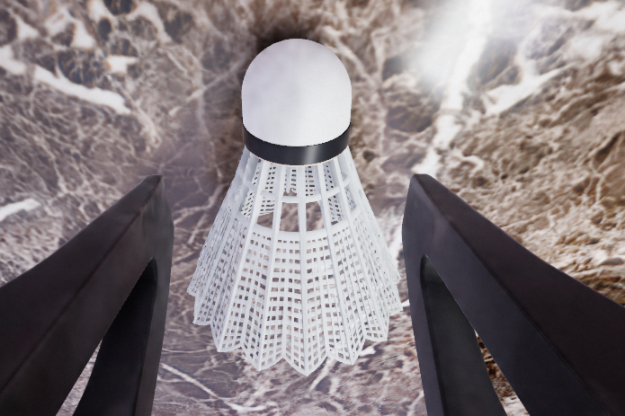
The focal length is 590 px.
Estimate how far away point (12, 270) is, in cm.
22.2
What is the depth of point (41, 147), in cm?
17.5
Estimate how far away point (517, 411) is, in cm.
31.8
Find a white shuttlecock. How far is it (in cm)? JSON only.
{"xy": [296, 102], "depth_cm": 13.0}
